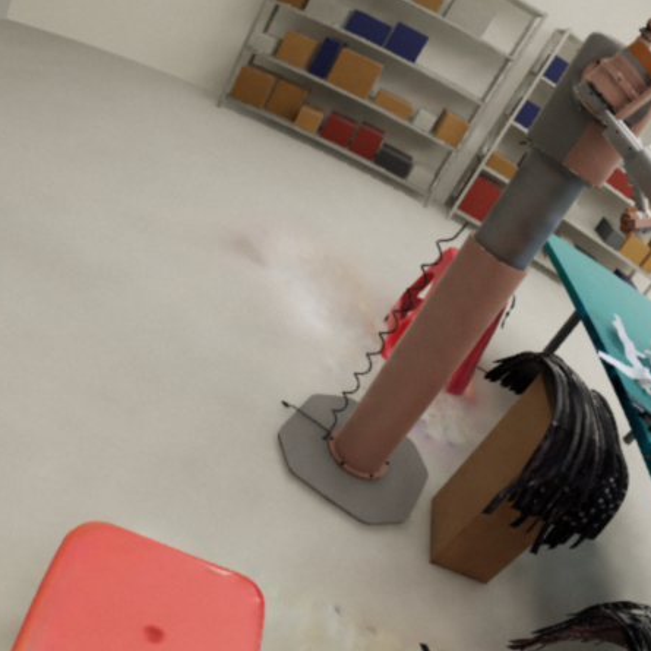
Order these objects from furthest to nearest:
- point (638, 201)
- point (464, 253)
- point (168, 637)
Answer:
1. point (638, 201)
2. point (464, 253)
3. point (168, 637)

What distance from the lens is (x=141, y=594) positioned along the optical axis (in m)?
0.66

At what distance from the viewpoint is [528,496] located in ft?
4.02

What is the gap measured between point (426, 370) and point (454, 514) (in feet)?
1.48

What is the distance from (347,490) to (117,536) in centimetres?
101.0

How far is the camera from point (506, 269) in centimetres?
132.9

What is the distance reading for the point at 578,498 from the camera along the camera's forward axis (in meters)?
1.21

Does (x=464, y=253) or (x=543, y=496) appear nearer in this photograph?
(x=543, y=496)

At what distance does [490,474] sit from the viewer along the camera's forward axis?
149.9 centimetres

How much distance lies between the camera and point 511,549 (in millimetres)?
1499

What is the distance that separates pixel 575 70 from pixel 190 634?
1.19 m

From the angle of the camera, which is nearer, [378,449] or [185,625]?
[185,625]

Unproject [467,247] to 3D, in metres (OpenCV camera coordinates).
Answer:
(0.342, -0.194, 1.380)

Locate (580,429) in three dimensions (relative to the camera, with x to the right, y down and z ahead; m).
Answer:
(0.590, 0.228, 1.234)

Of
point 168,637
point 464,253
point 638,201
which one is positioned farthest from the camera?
point 638,201

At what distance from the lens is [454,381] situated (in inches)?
93.06

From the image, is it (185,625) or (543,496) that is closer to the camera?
(185,625)

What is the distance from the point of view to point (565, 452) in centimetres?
121.8

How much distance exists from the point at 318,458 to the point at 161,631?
3.554ft

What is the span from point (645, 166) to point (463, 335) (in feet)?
2.35

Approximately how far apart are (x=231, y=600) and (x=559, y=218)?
1.08 meters

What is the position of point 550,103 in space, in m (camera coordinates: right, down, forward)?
(0.468, -0.491, 1.119)

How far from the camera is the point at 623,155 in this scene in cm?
83.6
